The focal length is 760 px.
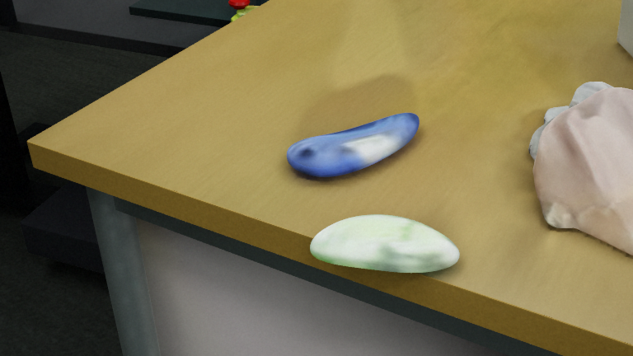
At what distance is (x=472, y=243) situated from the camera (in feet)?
2.029

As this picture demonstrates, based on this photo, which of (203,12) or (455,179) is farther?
(203,12)

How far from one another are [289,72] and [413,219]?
1.027ft

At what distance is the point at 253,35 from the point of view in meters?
0.989

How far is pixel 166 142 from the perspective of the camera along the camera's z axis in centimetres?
76.3

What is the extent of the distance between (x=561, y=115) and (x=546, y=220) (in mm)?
96

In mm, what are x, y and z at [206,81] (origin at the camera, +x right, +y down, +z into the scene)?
(-126, -110, 876)

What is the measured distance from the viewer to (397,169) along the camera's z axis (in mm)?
713

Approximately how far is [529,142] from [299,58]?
0.310 meters

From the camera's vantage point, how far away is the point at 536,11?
104.1 cm

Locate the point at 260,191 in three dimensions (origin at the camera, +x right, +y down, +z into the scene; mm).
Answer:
(-50, 12, 686)

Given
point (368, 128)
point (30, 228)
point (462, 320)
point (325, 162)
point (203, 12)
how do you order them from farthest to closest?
point (30, 228) → point (203, 12) → point (368, 128) → point (325, 162) → point (462, 320)

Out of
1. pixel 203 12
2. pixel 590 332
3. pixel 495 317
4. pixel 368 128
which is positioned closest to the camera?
pixel 590 332

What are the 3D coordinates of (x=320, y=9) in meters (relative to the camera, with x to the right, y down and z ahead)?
(0.005, -0.235, 1.061)

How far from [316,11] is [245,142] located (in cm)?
36.1

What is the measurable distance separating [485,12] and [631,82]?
0.251 m

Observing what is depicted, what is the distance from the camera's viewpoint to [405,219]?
2.020 ft

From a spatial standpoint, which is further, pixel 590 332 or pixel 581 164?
pixel 581 164

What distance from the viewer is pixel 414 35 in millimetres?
977

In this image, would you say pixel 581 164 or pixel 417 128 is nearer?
pixel 581 164

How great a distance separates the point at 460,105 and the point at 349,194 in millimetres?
207

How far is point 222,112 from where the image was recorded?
2.668 feet

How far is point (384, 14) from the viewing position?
40.98 inches
